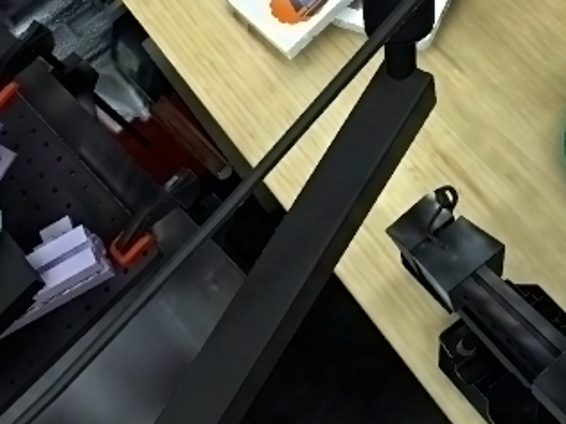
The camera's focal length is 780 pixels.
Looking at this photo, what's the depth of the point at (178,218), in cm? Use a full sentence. The camera is separated from the point at (178,218) by 76.4 centimeters.
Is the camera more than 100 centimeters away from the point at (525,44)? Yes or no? No.
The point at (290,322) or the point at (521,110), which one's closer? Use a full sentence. From the camera's viewpoint, the closer of the point at (521,110) and the point at (290,322) is the point at (290,322).
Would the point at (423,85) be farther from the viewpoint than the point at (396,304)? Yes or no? No.
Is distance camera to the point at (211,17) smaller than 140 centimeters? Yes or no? Yes.
